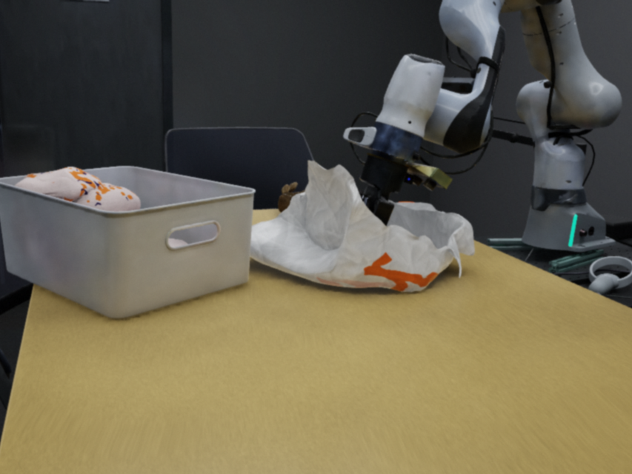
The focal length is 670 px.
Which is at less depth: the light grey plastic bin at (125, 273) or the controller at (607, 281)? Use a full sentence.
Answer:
Of the two, the light grey plastic bin at (125, 273) and the controller at (607, 281), the one nearest the camera is the light grey plastic bin.
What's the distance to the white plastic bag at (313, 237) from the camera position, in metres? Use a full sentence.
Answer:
The white plastic bag at (313, 237) sits 1.2 m from the camera.
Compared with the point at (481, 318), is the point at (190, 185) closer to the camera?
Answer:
nope
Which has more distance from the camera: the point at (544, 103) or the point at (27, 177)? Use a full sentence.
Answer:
Checking the point at (27, 177) against the point at (544, 103), the farther from the camera turns out to be the point at (544, 103).
